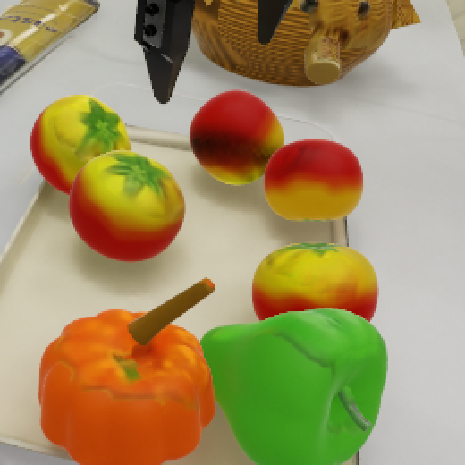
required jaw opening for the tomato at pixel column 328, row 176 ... 7 cm.
